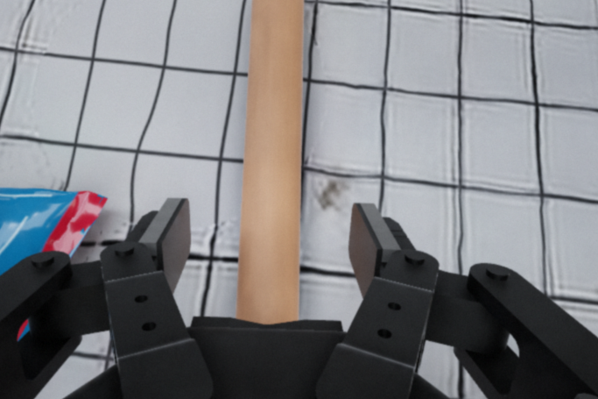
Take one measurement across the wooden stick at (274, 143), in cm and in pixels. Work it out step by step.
True span ≈ 2.6 cm
Edge pixels: (244, 142), (301, 145)
Span in the image = √((301 − 244)² + (145 − 142)²) = 57 px
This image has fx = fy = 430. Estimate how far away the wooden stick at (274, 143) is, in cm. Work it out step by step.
Depth = focal length × true span ÷ span in the image = 430 × 2.6 ÷ 57 = 19.6 cm
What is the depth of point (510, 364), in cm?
10.5
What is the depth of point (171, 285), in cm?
13.2
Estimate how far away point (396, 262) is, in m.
0.11
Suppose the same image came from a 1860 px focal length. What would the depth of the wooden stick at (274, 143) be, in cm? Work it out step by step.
Depth = focal length × true span ÷ span in the image = 1860 × 2.6 ÷ 57 = 84.8 cm
